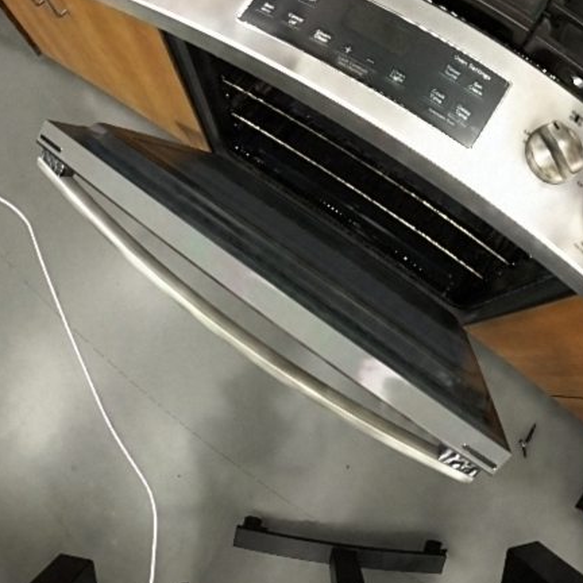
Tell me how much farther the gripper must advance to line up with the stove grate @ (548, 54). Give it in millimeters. 193
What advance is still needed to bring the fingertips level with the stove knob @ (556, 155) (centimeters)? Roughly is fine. 19
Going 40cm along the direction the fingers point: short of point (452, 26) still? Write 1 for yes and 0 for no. 0
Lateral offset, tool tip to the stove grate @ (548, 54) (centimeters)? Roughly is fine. 23 right
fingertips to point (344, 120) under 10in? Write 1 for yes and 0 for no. 0
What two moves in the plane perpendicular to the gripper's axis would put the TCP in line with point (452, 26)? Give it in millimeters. 152 right, 317 up
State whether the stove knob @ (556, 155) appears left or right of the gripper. right
